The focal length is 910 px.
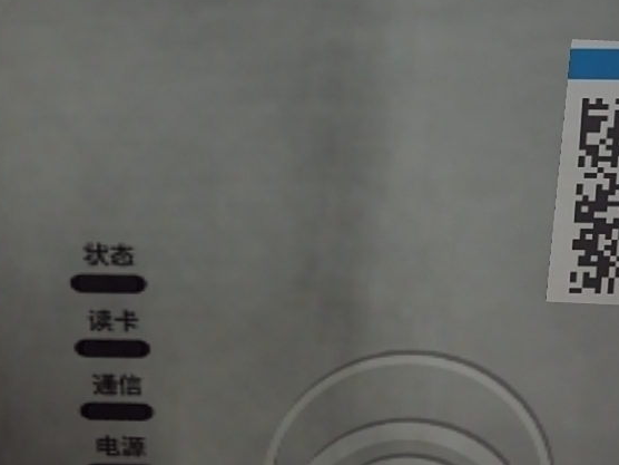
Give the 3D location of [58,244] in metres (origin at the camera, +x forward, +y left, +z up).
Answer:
(0.081, 0.022, -0.001)

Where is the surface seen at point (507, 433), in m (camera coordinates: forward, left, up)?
(0.084, -0.018, -0.018)

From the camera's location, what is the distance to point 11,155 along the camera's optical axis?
79mm

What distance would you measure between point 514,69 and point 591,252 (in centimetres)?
1.7

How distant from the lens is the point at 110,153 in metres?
0.08

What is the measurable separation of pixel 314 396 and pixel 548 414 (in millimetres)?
21

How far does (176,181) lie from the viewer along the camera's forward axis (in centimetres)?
7.9

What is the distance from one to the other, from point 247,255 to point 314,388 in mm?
14

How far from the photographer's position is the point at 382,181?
0.08 meters

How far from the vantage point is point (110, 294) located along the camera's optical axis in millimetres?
82

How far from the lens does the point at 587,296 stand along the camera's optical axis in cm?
8.0

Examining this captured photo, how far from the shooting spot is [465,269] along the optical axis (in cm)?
8.0

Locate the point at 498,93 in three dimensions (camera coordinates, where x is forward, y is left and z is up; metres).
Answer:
(0.076, -0.016, 0.012)

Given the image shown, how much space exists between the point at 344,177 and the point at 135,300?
0.02 m

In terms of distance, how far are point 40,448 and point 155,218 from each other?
25 mm

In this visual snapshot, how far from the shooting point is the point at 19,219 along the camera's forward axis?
0.264 feet

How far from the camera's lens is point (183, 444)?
0.09 m

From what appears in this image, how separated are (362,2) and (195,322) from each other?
0.104 ft
